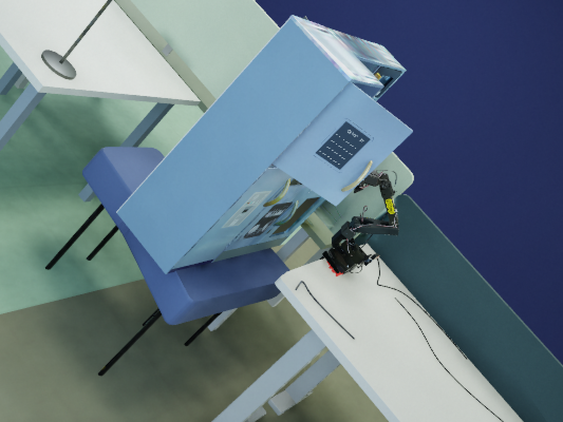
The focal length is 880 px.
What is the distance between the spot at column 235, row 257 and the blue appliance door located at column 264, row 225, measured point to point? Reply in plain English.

Looks like 0.17 metres.

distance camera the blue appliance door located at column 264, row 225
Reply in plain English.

About 2.85 metres from the camera.

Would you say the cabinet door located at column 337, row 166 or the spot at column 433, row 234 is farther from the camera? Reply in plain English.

The spot at column 433, row 234, it's more distant.

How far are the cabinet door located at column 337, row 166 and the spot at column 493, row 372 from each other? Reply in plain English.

The distance is about 1.00 metres.

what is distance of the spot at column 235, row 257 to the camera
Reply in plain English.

2.93 metres from the camera.

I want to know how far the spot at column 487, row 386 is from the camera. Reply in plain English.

Roughly 2.91 metres from the viewpoint.

